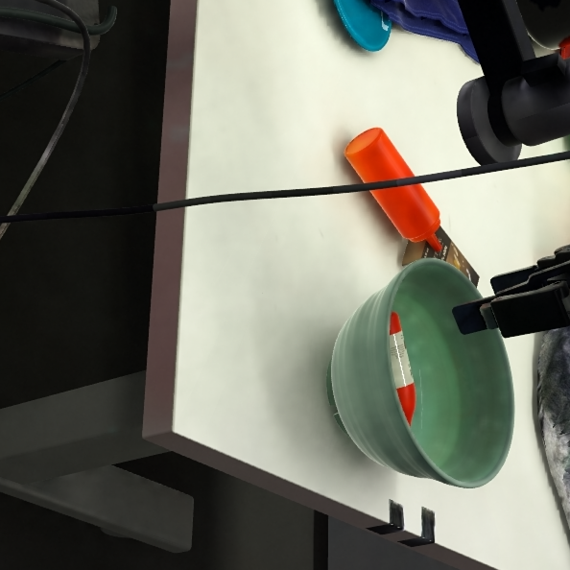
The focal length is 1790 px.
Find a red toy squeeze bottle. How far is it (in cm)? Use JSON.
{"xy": [419, 223], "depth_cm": 140.0}
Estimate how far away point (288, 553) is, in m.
2.500
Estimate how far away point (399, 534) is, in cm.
135.2
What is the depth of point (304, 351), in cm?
129.2
